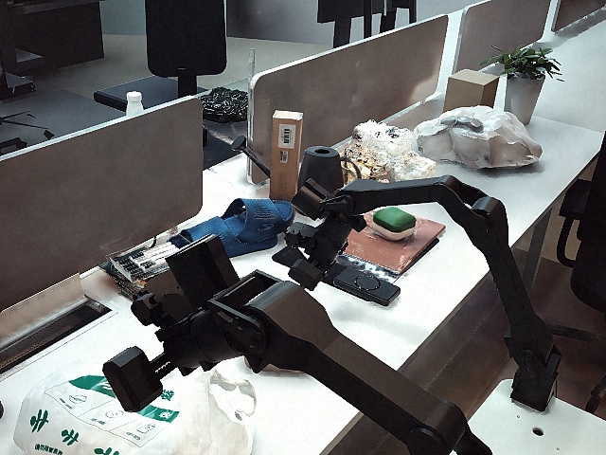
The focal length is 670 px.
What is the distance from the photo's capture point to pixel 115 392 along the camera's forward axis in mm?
715

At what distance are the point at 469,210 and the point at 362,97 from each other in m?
1.224

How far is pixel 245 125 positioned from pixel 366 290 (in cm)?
110.0

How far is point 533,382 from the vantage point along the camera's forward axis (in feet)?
3.925

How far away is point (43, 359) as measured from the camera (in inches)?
50.25

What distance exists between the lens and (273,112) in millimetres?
1887

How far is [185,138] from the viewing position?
5.319ft

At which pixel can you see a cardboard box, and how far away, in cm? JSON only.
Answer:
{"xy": [285, 127], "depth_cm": 165.8}

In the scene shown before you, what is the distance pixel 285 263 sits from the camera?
1614mm

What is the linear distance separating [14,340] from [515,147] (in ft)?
5.150

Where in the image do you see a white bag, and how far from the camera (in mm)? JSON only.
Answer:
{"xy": [517, 150], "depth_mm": 2154}

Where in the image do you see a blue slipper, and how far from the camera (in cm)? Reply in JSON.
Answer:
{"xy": [239, 219], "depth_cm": 168.6}

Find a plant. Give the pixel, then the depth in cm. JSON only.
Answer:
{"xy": [521, 80], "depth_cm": 247.8}

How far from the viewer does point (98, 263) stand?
5.008 ft

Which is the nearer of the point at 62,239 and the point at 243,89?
the point at 62,239

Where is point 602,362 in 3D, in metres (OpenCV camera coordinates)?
(1.134, 0.510, 2.541)

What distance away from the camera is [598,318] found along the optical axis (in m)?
2.786

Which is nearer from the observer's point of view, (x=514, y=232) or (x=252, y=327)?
(x=252, y=327)

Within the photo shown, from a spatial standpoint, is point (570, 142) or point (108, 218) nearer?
point (108, 218)

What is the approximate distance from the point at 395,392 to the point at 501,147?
1.689m

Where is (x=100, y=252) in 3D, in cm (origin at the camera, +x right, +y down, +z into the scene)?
(-45.8, 5.7, 152.1)
